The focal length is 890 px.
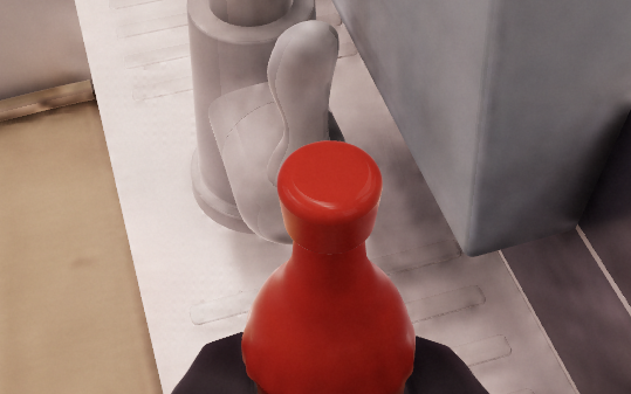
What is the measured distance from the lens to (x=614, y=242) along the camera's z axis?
0.708 ft

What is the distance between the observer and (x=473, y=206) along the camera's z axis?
8.18 inches

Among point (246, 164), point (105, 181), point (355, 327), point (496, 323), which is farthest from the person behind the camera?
point (105, 181)

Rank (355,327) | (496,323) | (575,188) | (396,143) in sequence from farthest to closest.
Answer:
(396,143) > (496,323) > (575,188) > (355,327)

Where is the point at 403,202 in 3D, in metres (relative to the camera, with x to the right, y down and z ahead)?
(0.029, 0.002, 0.299)

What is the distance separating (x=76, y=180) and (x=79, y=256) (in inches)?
1.89

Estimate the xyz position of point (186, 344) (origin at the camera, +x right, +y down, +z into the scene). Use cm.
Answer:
(-3.8, 4.4, 26.4)

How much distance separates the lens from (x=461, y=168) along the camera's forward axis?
205 mm

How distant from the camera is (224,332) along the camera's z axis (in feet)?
0.876

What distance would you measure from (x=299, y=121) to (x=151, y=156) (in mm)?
111

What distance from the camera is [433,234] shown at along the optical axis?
11.45 inches

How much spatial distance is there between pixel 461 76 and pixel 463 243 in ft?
0.182

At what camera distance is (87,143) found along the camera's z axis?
45.3 centimetres

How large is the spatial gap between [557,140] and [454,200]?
3.3cm

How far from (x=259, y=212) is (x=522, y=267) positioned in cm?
8.7

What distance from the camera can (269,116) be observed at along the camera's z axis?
9.51 inches

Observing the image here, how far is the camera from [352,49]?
34.7 centimetres

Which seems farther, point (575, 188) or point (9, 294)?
point (9, 294)

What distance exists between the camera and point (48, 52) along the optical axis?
17.45 inches

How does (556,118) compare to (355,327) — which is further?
(556,118)

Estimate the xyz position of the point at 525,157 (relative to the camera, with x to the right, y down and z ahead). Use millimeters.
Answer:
(46, -9, 196)

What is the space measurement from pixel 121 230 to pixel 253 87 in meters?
0.193

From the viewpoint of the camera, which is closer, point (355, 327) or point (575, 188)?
point (355, 327)
